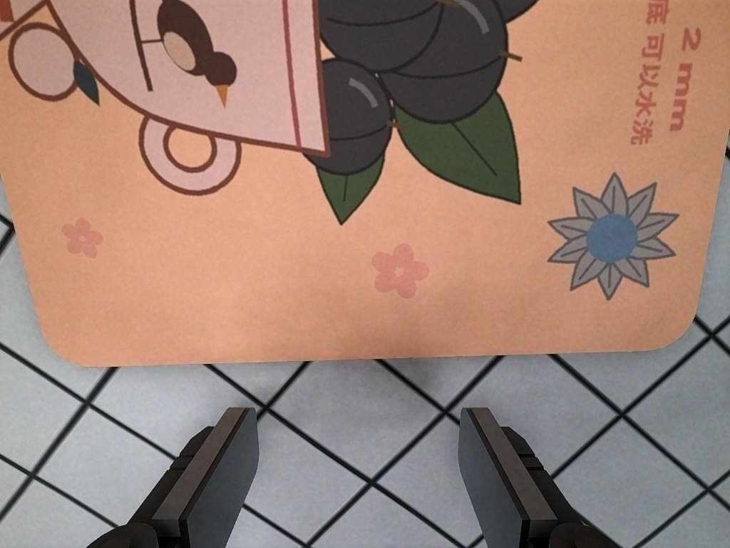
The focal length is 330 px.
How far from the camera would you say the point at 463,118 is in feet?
0.296

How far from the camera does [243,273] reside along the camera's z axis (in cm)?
9.9

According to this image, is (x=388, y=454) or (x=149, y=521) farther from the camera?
(x=388, y=454)

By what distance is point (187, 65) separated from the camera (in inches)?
3.44

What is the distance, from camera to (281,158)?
92mm

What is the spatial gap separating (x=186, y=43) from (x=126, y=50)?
0.016 metres

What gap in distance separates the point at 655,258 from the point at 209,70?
0.139 metres

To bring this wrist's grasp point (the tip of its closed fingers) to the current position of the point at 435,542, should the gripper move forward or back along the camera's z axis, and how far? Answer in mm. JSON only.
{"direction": "forward", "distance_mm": 27}

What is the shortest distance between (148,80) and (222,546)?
0.389 ft

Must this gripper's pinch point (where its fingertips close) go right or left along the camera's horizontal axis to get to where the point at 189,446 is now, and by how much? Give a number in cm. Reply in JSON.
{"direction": "left", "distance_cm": 4.3}

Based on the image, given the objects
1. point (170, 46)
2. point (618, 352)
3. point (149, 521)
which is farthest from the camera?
point (618, 352)

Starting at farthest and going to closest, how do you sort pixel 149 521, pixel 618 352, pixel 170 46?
pixel 618 352 → pixel 170 46 → pixel 149 521

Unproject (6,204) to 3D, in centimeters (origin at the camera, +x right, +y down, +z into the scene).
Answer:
(-10.7, -2.1, 9.8)

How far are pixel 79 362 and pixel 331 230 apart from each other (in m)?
0.092

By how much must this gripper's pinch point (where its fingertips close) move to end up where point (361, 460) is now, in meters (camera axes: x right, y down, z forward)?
(0.001, 0.018, 0.019)

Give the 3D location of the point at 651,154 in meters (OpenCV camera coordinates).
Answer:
(0.081, -0.034, 0.092)

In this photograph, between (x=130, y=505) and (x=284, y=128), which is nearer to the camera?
(x=284, y=128)

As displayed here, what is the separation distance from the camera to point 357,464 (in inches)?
4.59

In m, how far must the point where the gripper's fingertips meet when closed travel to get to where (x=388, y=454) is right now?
0.026

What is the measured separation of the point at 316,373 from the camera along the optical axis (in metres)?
0.109

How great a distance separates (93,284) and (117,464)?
67 millimetres

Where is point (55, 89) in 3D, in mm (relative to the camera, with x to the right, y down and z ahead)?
(-84, -50, 89)

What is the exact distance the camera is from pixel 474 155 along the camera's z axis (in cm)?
9.2

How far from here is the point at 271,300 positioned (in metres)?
0.101

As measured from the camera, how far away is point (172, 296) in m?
0.101

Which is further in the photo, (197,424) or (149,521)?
(197,424)
